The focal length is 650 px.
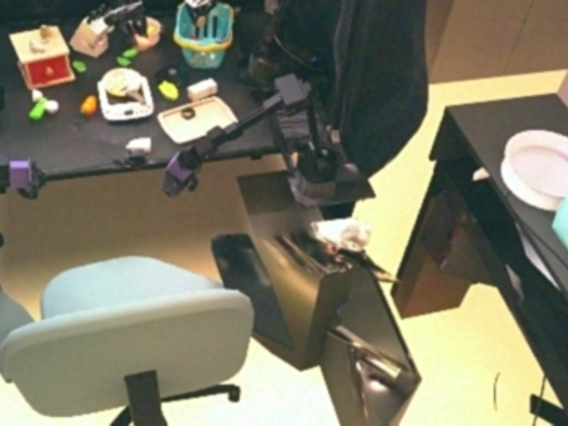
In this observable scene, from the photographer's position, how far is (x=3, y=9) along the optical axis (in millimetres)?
2243

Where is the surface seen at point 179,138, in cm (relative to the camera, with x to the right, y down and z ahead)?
(-31.8, -22.8, 198.8)

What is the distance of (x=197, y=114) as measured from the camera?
2.06 metres

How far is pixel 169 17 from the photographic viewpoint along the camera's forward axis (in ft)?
7.89

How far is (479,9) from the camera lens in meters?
3.17

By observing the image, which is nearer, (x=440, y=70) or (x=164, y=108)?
(x=164, y=108)

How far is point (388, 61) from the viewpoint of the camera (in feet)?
5.72

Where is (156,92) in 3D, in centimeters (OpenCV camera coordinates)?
(-41.6, -39.2, 212.4)

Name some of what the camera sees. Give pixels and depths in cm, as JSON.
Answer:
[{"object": "wooden box", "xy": [56, 58], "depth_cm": 205.4}, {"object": "slanted block", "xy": [89, 36], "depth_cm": 215.2}, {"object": "blue basket", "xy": [207, 43], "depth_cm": 211.7}, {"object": "bowl", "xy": [539, 160], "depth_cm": 174.3}, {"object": "tray", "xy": [178, 124], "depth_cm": 202.5}]

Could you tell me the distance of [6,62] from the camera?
215.8 centimetres

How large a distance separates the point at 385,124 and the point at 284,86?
1.353 feet

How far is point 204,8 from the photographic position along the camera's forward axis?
2209 millimetres

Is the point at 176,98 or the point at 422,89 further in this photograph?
the point at 176,98

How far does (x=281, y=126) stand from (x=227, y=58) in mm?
389

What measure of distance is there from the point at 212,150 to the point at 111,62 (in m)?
0.80

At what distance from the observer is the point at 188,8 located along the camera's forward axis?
213.9 cm

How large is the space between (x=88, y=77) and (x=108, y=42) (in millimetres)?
207

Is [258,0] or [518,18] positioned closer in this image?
[258,0]
